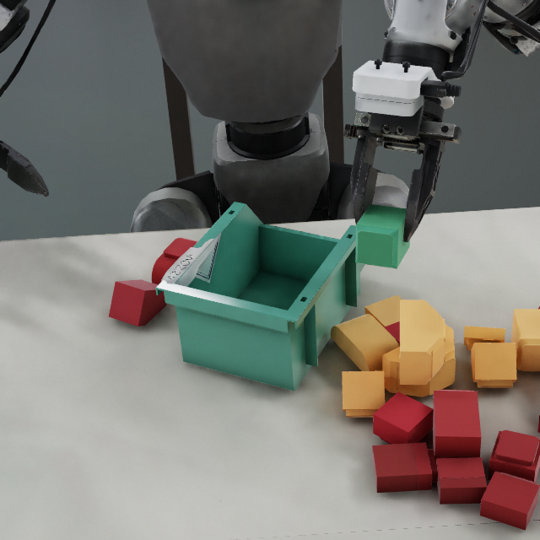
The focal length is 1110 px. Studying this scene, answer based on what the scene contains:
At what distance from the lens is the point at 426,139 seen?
31.85 inches

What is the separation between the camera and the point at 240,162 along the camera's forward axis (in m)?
1.243

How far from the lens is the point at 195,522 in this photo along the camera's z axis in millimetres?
761

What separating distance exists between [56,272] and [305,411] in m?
0.304

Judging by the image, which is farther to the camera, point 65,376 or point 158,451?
point 65,376

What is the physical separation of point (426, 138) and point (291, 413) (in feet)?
0.756

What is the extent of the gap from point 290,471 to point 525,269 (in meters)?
0.319

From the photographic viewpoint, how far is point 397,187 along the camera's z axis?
1255 millimetres

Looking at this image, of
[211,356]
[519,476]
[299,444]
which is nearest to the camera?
[519,476]

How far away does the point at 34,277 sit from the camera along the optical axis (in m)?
1.019

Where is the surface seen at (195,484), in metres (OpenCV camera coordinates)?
(-0.053, 0.153, 0.791)

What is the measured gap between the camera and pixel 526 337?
0.857 meters

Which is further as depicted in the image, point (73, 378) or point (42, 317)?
point (42, 317)

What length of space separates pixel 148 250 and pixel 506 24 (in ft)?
1.273

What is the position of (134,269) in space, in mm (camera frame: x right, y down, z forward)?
(-125, 0, 1020)

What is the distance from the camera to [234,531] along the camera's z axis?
2.468 feet

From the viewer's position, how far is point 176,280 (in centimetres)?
86.1
